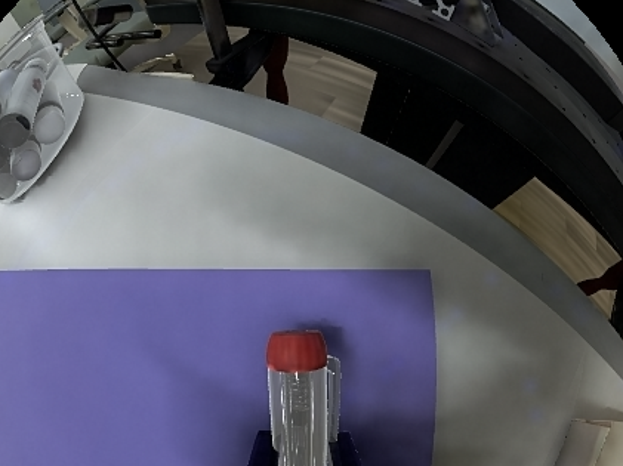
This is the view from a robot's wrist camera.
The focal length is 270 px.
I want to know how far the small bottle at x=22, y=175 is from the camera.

Approximately 8.7 centimetres.

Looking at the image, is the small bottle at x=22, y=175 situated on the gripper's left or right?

Left, that's it.

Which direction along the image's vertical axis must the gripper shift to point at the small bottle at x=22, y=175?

Head up to aim at the small bottle at x=22, y=175.

